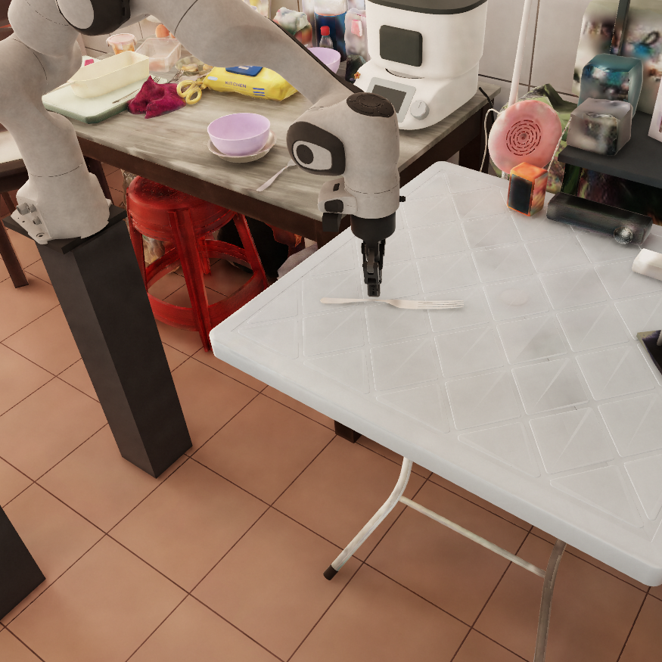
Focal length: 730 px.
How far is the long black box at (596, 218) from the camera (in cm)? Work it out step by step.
Physical span ≈ 20.8 cm
Opposite edges: (547, 205), (648, 233)
Apparent span = √((648 - 547)² + (233 - 205)²) = 105 px
Distance from the camera = focal length · physical span / apparent span = 730 · 20.8 / 105 = 144.6 cm
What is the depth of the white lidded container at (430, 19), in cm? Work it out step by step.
Physical span ≈ 29.9 cm
Opposite edges: (366, 16), (484, 30)
Apparent span = √((484 - 366)² + (30 - 16)²) = 119 px
Distance from the camera = focal length · physical span / apparent span = 730 · 29.9 / 119 = 183.4 cm
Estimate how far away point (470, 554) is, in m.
1.785
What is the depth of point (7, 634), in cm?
167.2
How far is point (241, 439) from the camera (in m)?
2.088
